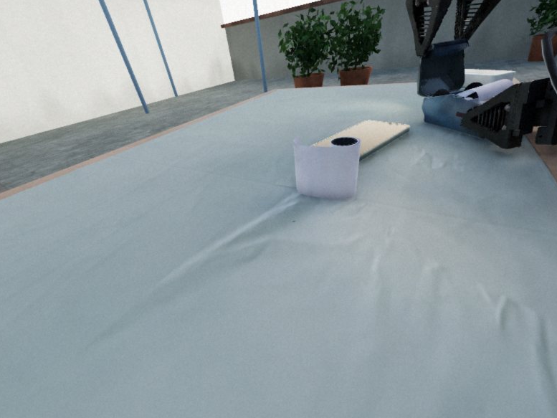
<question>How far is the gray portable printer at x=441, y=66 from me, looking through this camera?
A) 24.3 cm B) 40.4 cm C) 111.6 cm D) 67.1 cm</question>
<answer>B</answer>
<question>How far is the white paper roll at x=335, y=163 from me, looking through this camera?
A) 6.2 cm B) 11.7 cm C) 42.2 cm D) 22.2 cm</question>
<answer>D</answer>
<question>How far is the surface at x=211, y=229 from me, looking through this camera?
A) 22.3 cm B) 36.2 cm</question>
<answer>A</answer>
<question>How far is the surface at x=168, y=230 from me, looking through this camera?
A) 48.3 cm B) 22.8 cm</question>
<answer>B</answer>
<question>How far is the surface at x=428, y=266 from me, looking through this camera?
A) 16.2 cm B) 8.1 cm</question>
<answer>A</answer>
